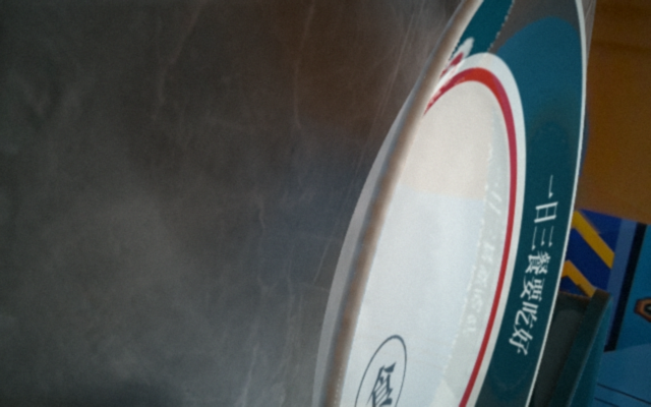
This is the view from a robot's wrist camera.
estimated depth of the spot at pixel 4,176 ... 0.116m.
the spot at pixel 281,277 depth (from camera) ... 0.207m.
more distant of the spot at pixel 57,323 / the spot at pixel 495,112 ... The spot at pixel 495,112.
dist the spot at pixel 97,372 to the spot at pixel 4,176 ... 0.060m.
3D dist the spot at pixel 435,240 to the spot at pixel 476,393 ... 0.085m.
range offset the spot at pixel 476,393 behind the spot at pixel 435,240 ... 0.057m.
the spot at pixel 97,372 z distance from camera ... 0.148m.
